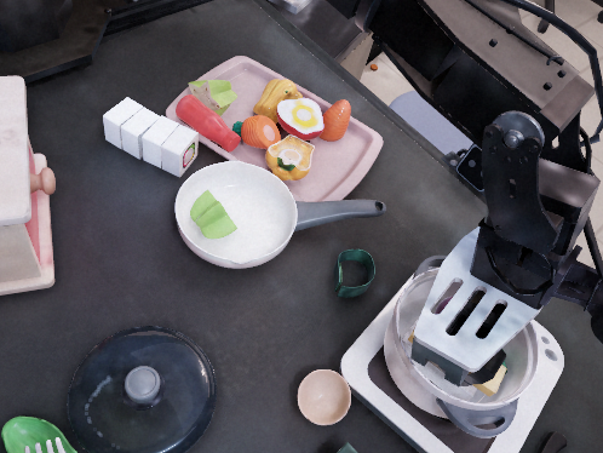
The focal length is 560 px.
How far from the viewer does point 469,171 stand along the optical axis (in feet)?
2.080

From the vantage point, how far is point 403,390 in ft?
1.437

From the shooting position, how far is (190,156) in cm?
58.1

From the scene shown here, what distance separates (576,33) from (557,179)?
3.01 inches

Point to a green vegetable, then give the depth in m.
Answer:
(206, 214), 0.508 m

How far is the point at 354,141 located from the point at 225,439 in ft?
1.192

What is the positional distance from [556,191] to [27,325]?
41.3cm

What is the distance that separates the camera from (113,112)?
1.858 ft

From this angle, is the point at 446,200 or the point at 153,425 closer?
the point at 153,425

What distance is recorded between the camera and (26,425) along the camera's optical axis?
41.4 centimetres

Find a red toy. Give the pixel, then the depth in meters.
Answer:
(214, 127), 0.592 meters

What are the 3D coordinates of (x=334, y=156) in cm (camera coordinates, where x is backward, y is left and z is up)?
(-63.4, -3.8, 7.9)

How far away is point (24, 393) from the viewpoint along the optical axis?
0.433 meters

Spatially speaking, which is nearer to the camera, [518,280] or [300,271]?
[518,280]

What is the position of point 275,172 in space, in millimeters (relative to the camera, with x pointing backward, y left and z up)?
(-587, 27, 57)

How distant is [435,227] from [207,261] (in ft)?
0.825

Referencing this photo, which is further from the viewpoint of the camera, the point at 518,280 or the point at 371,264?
the point at 371,264

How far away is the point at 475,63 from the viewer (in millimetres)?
262

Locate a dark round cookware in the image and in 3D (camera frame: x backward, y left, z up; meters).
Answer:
(138,419), at (-0.423, 0.124, -0.146)

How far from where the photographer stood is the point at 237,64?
2.231 feet
